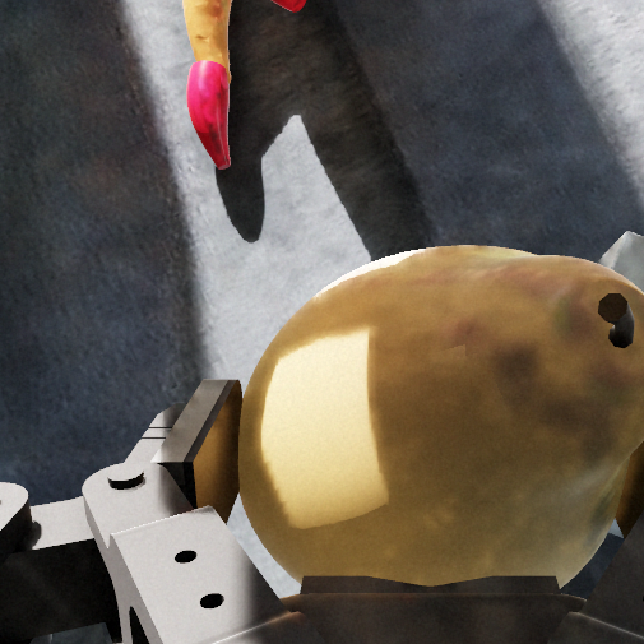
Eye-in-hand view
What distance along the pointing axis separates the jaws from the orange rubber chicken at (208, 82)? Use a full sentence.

The remaining forward travel before the fingers are even with the orange rubber chicken at (208, 82) is 0.150 m.

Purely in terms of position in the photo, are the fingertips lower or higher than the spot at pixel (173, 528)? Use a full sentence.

The fingertips are higher in the photo.

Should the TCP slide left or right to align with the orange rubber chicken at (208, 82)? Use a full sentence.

Aligning the TCP with the orange rubber chicken at (208, 82) requires a shift to the left.

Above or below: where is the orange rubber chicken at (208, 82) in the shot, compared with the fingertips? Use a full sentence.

In the shot, the orange rubber chicken at (208, 82) is above the fingertips.

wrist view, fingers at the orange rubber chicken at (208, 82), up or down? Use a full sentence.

To aim directly at the orange rubber chicken at (208, 82), the end effector must shift, in its own camera frame, up.

